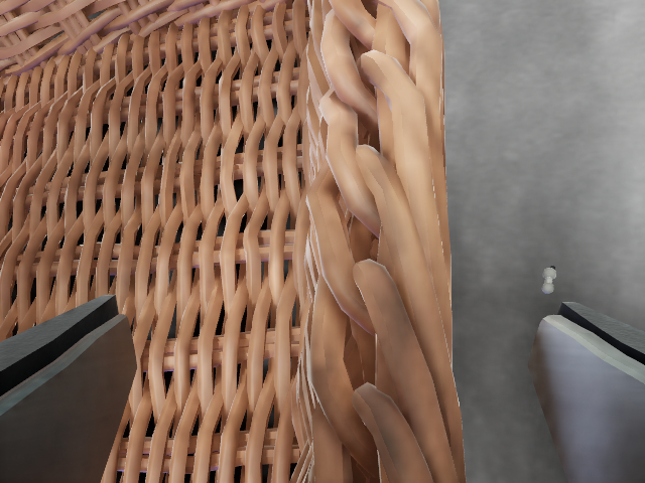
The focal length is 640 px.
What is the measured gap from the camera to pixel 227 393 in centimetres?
12.1

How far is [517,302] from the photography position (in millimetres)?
121

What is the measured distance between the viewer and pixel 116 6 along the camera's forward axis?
0.169 metres

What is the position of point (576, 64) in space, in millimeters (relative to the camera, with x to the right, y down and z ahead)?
(55, -38, 137)

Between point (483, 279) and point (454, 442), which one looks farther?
point (483, 279)

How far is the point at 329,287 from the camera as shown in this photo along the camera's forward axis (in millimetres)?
68

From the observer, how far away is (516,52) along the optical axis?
144mm

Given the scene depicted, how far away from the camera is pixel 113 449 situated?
122 millimetres

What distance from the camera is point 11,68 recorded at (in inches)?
7.34

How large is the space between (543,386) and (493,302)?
46mm

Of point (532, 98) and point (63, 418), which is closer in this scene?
point (63, 418)

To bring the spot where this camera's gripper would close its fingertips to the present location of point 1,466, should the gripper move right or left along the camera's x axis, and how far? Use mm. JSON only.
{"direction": "left", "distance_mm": 29}

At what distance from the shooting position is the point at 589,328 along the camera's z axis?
0.072m

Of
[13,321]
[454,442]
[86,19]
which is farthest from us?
[86,19]

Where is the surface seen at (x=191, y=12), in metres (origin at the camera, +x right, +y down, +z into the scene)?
(-0.034, -0.059, 0.165)

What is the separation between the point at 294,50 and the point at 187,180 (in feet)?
0.137

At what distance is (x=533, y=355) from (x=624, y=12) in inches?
3.75

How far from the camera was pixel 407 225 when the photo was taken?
65mm

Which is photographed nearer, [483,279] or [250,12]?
[483,279]

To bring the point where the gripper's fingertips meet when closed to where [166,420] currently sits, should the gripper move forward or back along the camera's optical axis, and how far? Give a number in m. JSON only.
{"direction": "forward", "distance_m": 0.036}

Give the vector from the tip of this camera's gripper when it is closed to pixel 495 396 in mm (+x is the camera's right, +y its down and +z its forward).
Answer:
(29, 16, 29)

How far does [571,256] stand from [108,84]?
122 mm

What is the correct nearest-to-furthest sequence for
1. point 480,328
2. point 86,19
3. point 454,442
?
1. point 454,442
2. point 480,328
3. point 86,19

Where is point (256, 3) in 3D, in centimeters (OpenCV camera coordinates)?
(-1.7, -6.1, 16.2)

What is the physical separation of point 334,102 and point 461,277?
0.062 metres

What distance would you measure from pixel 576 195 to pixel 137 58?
115 millimetres

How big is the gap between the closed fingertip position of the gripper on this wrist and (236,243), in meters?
0.052
